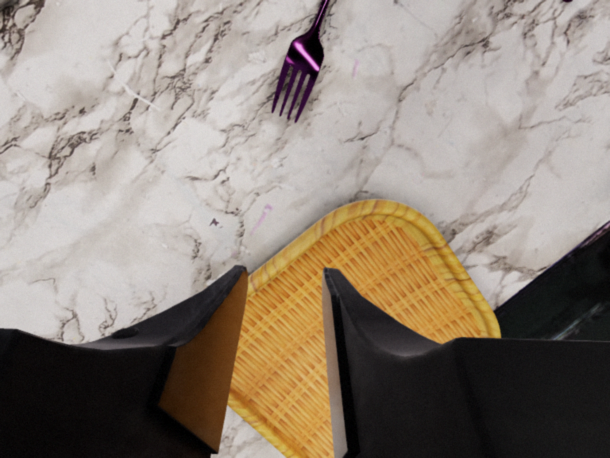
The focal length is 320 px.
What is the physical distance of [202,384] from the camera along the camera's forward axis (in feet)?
0.282

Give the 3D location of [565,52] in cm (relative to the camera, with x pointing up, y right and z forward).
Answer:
(13.0, 19.1, 23.6)

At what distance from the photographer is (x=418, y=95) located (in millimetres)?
229

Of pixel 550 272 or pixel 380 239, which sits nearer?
pixel 380 239

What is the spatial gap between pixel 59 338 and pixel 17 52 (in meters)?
0.191

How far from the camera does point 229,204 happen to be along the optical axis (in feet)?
0.754

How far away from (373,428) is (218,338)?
54 millimetres

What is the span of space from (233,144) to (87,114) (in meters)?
0.092

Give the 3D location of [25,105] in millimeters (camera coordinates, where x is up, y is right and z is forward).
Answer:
(77, -174, 200)

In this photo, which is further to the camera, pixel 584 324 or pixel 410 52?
pixel 584 324

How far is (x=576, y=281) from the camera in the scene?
280 mm

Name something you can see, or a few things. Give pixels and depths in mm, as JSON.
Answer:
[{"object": "purple fork", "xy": [299, 49], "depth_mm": 211}]

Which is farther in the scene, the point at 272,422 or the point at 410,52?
the point at 272,422

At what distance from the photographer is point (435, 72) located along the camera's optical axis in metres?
0.227

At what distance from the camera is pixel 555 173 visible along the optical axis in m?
0.257

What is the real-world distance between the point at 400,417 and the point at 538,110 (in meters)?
0.279

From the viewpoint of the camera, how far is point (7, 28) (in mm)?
190

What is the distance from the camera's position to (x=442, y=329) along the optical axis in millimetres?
261
